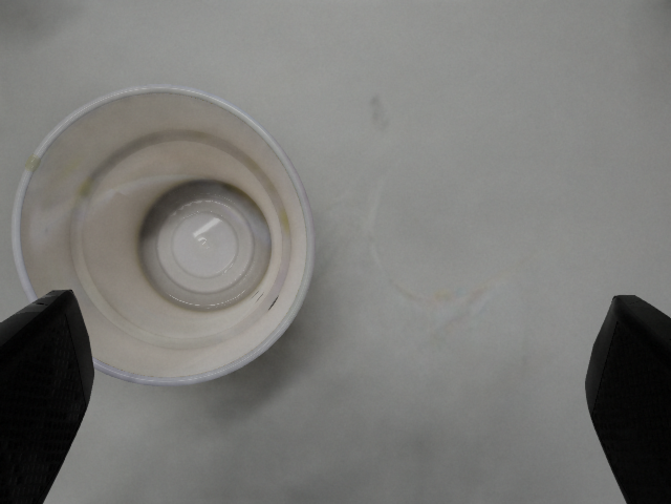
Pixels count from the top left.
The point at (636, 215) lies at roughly 26.2 cm from the camera.
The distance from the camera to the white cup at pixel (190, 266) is 24.0 cm.
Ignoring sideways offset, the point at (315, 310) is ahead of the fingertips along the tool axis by 11.0 cm.
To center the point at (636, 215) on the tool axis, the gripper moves 11.5 cm right and 3.9 cm down.
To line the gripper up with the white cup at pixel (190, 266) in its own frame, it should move 5.5 cm left and 4.5 cm down.
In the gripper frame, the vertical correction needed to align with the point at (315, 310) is 6.6 cm down.
